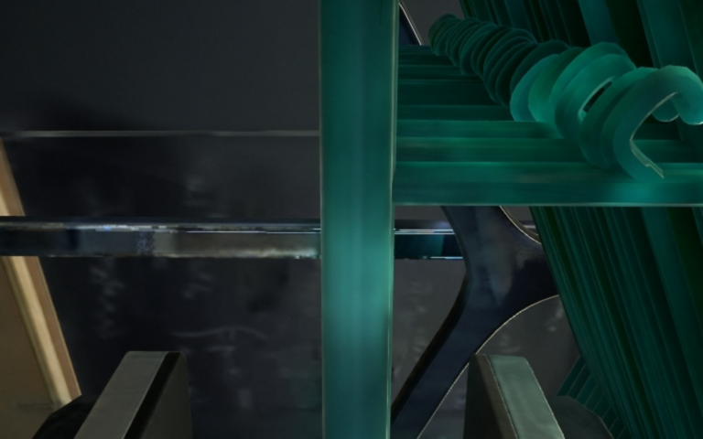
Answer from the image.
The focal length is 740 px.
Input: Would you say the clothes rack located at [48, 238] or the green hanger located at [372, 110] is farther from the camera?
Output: clothes rack
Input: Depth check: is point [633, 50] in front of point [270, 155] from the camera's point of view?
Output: Yes.
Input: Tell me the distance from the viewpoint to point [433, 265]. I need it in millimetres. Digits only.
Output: 1646
